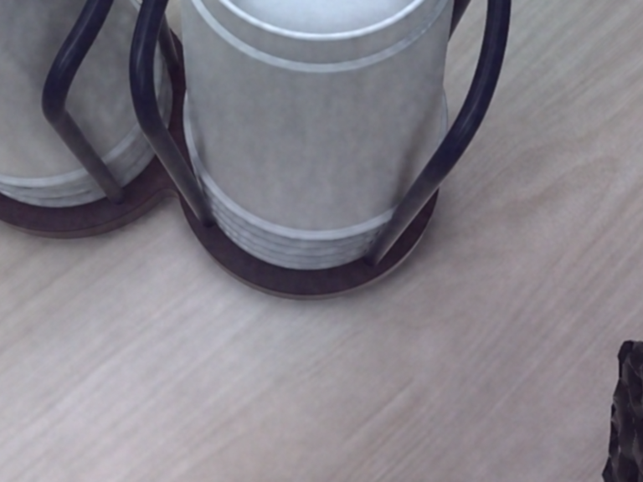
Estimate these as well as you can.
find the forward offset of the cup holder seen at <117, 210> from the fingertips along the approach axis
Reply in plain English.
Still 20.5cm.
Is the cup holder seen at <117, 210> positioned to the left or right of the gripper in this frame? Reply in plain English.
It's left for the cup holder seen at <117, 210>.
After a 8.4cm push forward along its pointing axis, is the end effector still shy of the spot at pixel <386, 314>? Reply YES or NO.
YES
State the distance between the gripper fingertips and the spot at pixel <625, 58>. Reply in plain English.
About 31.3cm straight-line.
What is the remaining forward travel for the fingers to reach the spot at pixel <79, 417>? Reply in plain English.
15.4cm in the pointing direction.
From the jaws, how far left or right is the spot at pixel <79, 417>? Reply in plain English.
8.9cm left.
